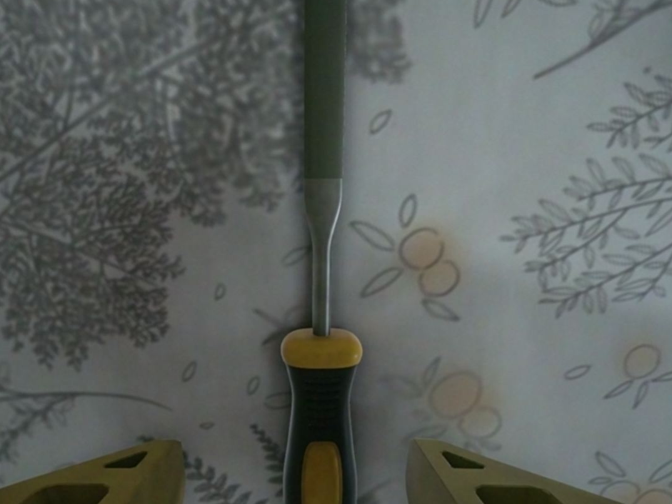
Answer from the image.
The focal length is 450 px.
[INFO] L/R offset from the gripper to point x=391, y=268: 2.1 centimetres to the right
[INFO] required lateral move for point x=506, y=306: Right
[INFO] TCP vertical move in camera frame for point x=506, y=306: Up
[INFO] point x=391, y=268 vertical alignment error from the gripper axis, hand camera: 3.4 centimetres up
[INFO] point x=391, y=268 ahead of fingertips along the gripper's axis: 2.2 centimetres
